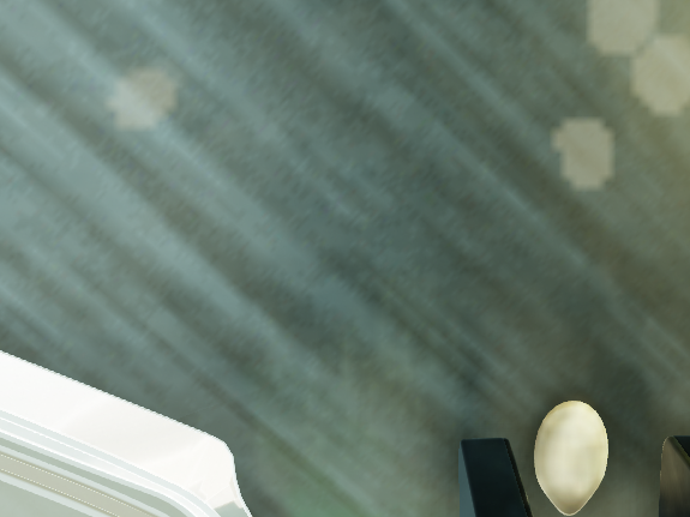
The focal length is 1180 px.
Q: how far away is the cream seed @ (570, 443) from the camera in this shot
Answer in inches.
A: About 6.9 in from the camera.
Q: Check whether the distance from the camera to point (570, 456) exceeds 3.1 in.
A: yes
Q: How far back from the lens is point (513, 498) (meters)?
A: Looks like 0.143 m.
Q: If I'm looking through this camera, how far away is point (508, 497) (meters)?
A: The camera is 0.143 m from point (508, 497).
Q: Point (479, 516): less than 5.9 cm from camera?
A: no
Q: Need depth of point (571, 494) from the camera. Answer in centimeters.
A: Approximately 17.8 cm.
